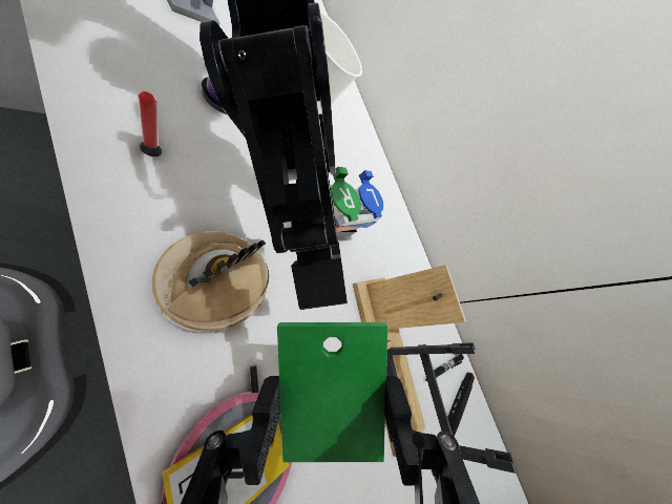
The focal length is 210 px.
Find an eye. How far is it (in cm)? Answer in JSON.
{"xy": [236, 285], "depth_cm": 15.2}
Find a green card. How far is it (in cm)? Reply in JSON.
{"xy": [322, 380], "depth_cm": 10.4}
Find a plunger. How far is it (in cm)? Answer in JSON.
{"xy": [148, 101], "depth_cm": 15.3}
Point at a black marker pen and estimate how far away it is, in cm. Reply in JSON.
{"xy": [463, 393], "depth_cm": 37.6}
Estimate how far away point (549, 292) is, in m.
0.340
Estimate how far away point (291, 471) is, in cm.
18.8
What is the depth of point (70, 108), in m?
0.170
